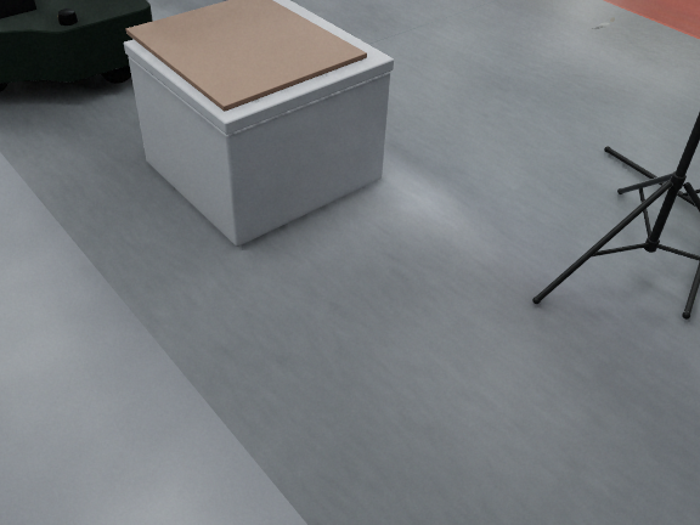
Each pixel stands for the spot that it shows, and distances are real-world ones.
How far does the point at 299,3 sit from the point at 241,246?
1.805 m

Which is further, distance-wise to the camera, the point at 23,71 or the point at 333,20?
the point at 333,20

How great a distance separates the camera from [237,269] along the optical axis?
2213mm

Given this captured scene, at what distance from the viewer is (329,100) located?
2.191 m

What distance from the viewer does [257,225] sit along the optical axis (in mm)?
2282

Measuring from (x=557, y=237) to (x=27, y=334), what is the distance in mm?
1598

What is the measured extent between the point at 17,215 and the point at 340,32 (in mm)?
1191

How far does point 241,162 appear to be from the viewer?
2094 mm

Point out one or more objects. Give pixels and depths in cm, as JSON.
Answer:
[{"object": "brown board", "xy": [270, 60], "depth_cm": 220.2}, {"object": "white box", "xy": [323, 137], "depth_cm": 226.3}]

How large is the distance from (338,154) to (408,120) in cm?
60.7

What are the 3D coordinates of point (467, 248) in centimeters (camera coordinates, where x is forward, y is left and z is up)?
(232.1, -36.3, 4.3)

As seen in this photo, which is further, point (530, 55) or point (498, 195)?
point (530, 55)

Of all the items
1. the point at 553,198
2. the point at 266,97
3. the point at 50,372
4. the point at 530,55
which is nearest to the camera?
the point at 50,372

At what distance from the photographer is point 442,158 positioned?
8.791 feet

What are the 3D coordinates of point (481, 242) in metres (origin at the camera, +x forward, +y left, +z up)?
(2.345, -0.413, 0.063)

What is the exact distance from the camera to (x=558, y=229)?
7.898 ft

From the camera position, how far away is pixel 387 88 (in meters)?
2.328

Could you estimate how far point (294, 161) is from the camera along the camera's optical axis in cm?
223.5
